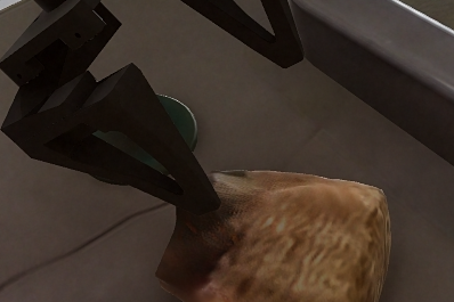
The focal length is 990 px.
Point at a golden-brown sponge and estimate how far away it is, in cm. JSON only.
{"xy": [299, 263], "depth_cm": 42.1}
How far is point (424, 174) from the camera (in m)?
0.515
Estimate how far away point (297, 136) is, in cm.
54.7
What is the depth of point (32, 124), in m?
0.380
